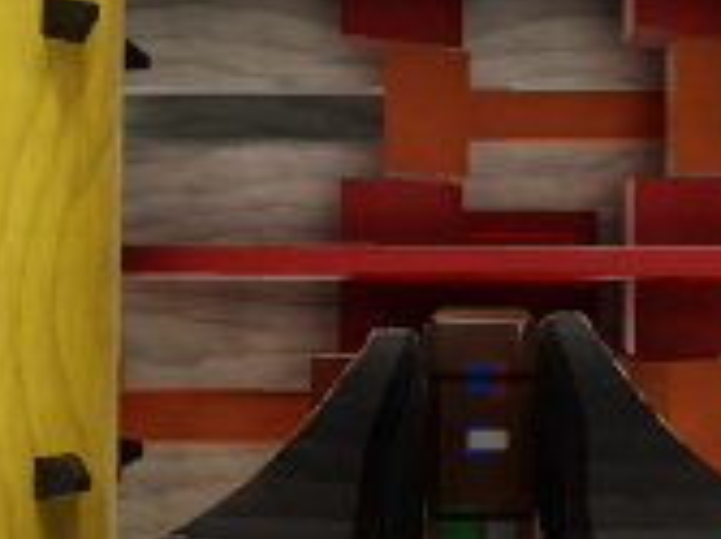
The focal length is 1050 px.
- How far is the orange bar near x=705, y=105 from where the picture was taken? A rough figure will do. Write numbers in words.
- fifteen centimetres
- Find the distance between the orange bar near x=705, y=105 and the drum near x=36, y=282. A rough figure will do. Write numbers in words.
- ten centimetres
- camera distance: the drum near x=36, y=282 less than the point at x=170, y=49?
- yep
- What is the depth value of the point at x=161, y=368? A rough figure will do. Write numbers in words.
- seventeen centimetres
- Less than 40 centimetres from the camera: is that where the point at x=304, y=148 is?
- yep
- Depth of the point at x=338, y=62 from the viewer? A rough figure will do. Write numbers in words.
- seventeen centimetres
- Estimate how far from the lens the point at x=166, y=183 is. A rough figure will do. Write numbers in words.
- seventeen centimetres
- Depth estimate for the point at x=200, y=476, please. A rough figure will do. Write numbers in words.
- seventeen centimetres
